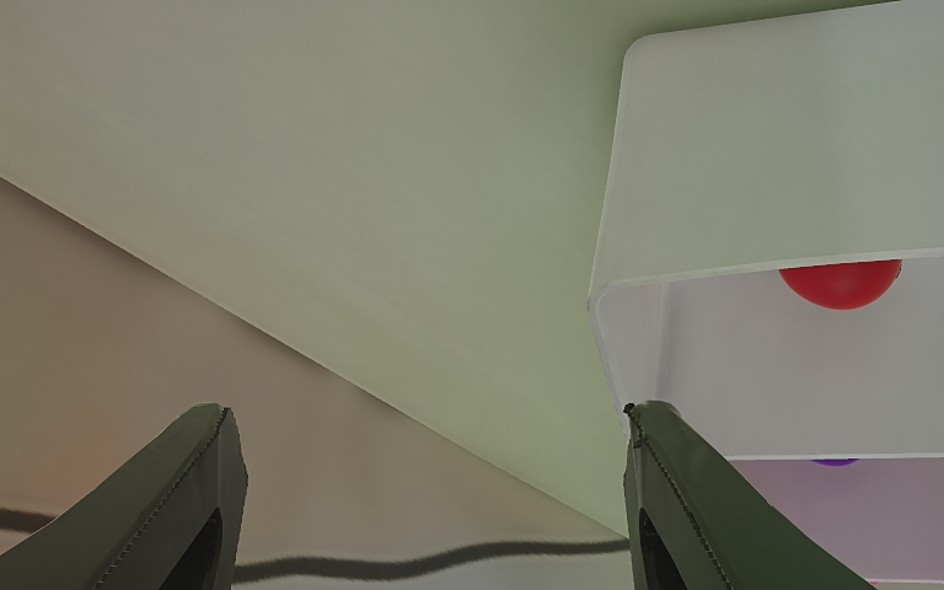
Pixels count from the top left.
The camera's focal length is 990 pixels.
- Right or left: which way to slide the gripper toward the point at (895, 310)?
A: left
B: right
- B
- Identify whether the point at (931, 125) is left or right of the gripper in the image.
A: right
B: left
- A
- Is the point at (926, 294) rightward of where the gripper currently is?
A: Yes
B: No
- A
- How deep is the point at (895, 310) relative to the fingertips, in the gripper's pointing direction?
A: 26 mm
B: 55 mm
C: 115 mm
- C
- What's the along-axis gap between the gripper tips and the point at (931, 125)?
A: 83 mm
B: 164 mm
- A
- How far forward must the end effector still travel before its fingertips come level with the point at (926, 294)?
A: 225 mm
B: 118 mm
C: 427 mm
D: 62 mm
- B
